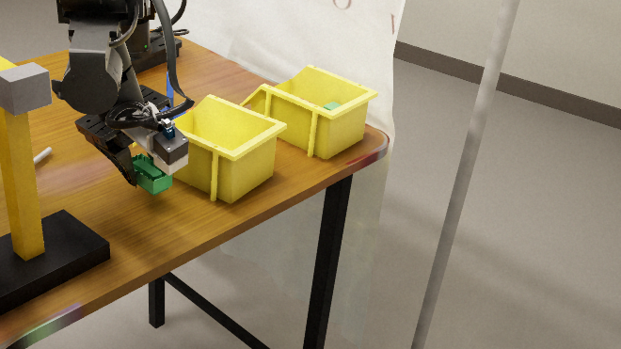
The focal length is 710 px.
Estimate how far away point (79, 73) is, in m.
0.707
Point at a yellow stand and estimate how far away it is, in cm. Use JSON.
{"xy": [29, 241], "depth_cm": 75.7}
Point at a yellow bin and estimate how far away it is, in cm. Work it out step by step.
Location: (334, 127)
Edge pixels: (257, 88), (363, 132)
Apparent span = √((363 - 257)² + (132 - 88)²) = 115 px
Physical span ≈ 17.7 cm
Distance = focal length × physical span / apparent span = 710 × 17.7 / 115 = 109.3 cm
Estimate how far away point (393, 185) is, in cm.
240.2
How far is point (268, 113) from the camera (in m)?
1.068
